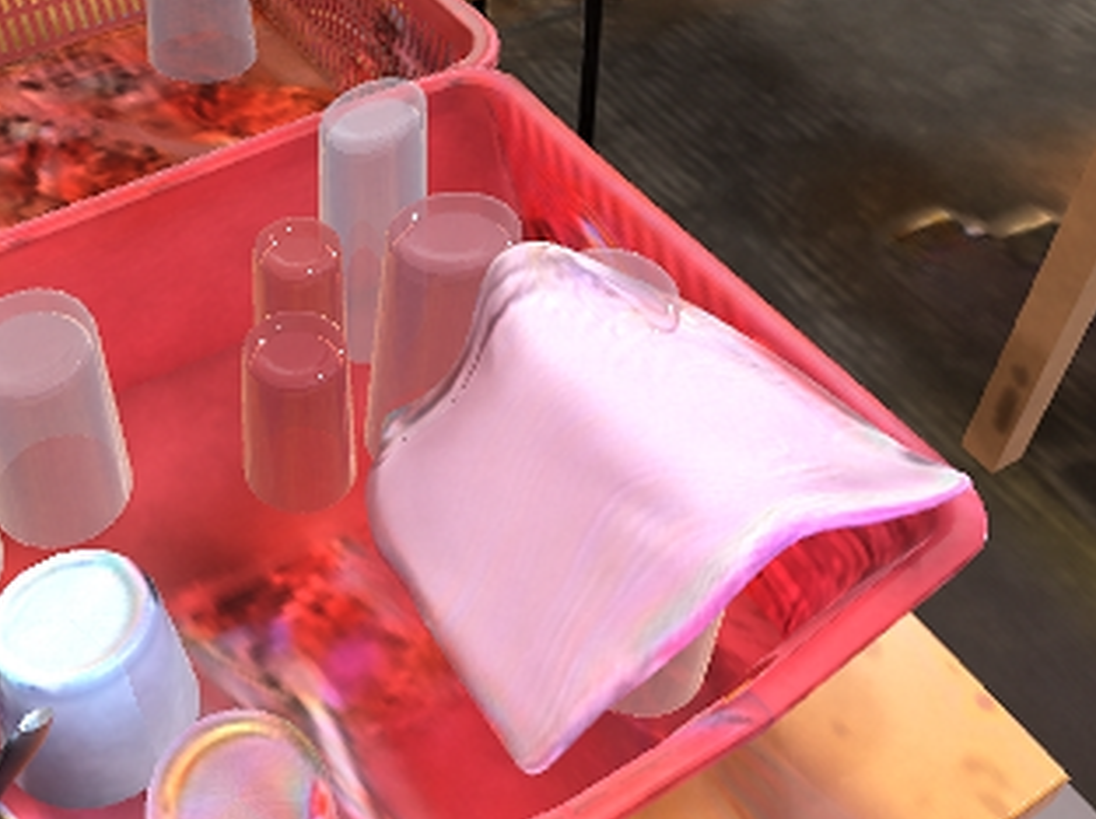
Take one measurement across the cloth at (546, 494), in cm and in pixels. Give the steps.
True span ≈ 16.7 cm
Endpoints: (402, 590), (766, 350)
Span in the image = √((766 − 402)² + (590 − 350)²) = 436 px
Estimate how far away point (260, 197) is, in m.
0.666
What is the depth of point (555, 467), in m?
0.496
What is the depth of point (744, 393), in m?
0.518
